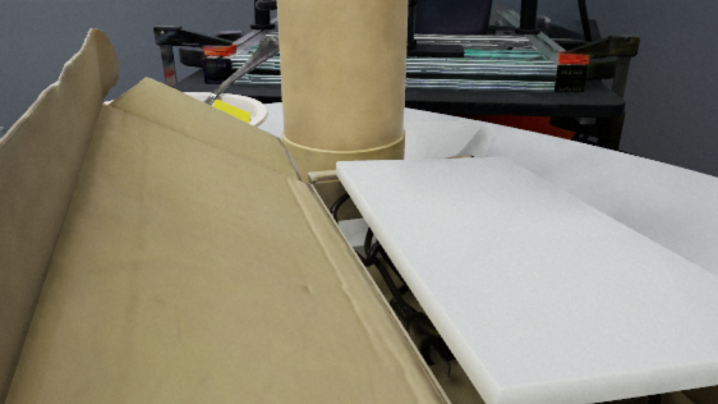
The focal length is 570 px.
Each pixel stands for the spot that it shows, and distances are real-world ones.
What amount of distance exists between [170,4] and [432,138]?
1.33m

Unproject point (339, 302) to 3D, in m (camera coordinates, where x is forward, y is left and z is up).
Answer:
(0.222, 0.008, -0.039)

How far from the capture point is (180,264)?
0.19 meters

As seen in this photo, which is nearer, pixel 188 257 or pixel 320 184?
pixel 188 257

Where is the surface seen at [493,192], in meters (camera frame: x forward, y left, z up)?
(0.309, -0.073, 0.005)

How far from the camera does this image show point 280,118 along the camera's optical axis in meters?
0.65

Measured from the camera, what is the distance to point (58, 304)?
0.14m

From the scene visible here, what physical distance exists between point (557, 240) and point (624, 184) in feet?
0.87

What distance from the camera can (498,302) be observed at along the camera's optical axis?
192 mm

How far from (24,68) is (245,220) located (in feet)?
5.01

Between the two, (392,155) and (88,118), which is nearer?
(88,118)

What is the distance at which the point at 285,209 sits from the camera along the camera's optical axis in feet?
0.97

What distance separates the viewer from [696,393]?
0.24m

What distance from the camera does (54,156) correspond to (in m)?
0.17

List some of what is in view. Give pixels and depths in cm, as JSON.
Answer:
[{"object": "white rectangular slab", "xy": [523, 266], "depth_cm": 22.0}, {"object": "coiled power adapter cable", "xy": [390, 283], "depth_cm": 30.0}, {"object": "metal utensil", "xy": [271, 44], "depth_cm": 54.3}]

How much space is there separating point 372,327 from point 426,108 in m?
0.53

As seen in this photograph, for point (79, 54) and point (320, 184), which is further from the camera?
point (320, 184)

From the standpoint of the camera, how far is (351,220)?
37.9 cm
